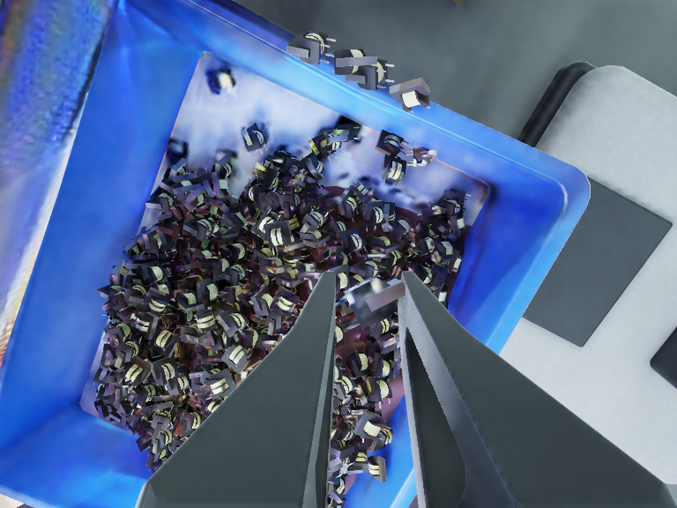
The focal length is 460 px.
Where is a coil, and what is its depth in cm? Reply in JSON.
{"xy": [366, 298], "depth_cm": 11.7}
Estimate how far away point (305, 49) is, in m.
0.200
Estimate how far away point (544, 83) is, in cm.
74.6
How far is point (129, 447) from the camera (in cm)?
37.4
